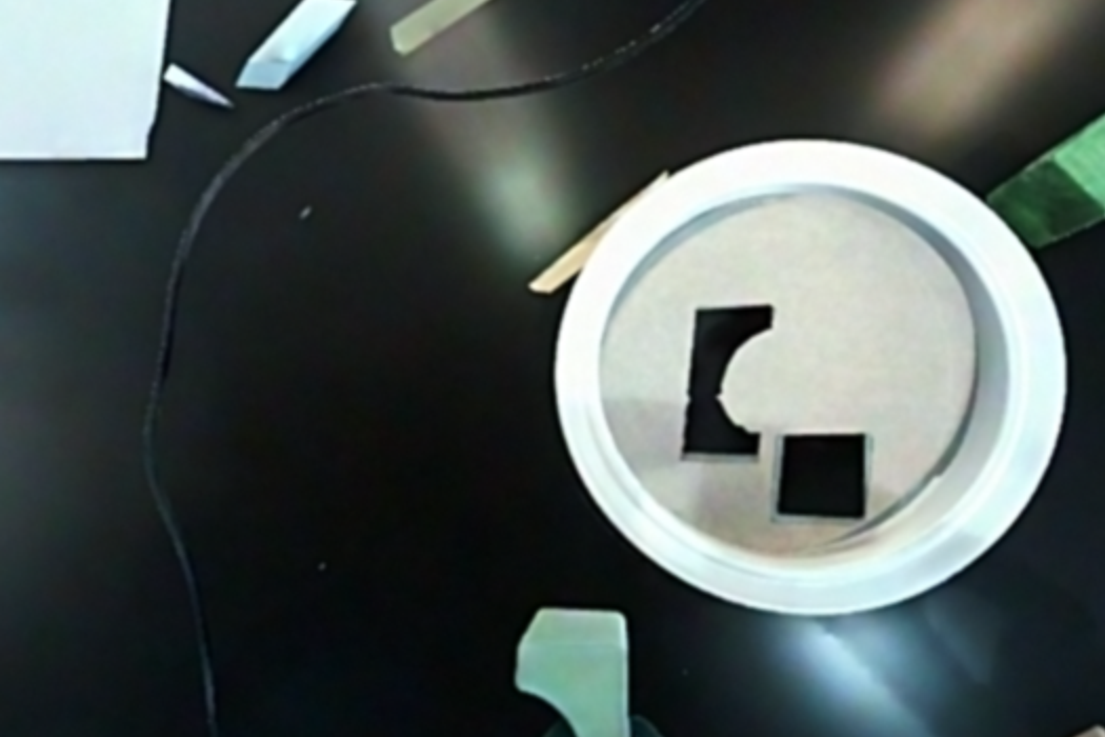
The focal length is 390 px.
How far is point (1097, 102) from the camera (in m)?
0.167
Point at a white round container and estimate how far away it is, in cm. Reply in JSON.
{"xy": [762, 399], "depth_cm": 15.6}
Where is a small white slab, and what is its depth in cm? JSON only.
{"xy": [297, 26], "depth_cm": 21.4}
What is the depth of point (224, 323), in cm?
21.9
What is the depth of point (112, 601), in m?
0.215
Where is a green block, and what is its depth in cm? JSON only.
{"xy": [1061, 186], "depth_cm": 14.4}
